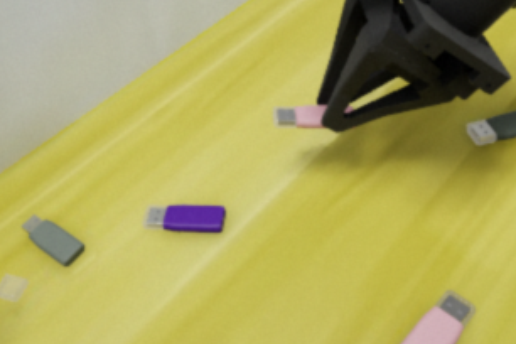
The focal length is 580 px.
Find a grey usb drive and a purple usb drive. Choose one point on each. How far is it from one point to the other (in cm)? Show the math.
Grey usb drive: pixel (49, 233), depth ~ 38.7 cm
Purple usb drive: pixel (184, 213), depth ~ 38.7 cm
Offset in the image plane ~ 9.2 cm
Depth offset = 38.7 - 38.7 = 0.0 cm
Total distance = sqrt(offset in the image plane**2 + depth offset**2) = sqrt(9.2**2 + 0.0**2) = 9.2 cm
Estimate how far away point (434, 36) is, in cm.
27.9
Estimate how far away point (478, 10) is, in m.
0.30
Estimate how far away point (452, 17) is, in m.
0.30
